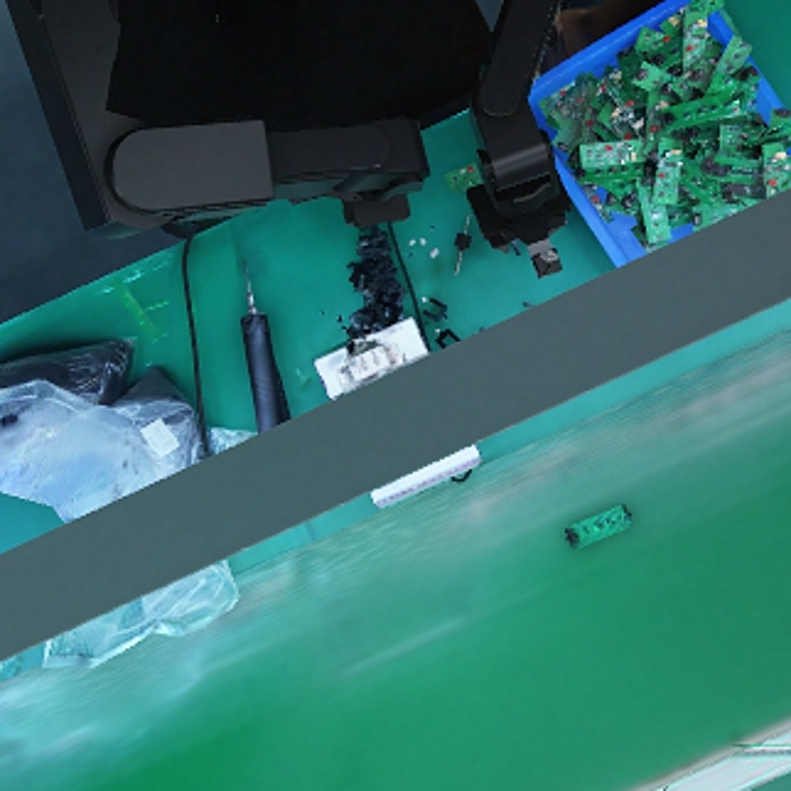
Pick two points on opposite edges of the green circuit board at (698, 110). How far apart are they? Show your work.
Physical span ≈ 7.7 cm
Edges: (663, 120), (731, 102)
Span in pixels = sqrt((731 - 663)^2 + (120 - 102)^2) = 70 px
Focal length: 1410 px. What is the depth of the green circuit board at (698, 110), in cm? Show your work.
Depth = focal length * physical span / span in pixels = 1410 * 7.7 / 70 = 155.1 cm
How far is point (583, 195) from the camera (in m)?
1.65
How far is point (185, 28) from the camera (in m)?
2.23
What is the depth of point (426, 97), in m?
2.18
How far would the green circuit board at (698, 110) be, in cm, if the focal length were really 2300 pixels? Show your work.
Depth = focal length * physical span / span in pixels = 2300 * 7.7 / 70 = 253.0 cm
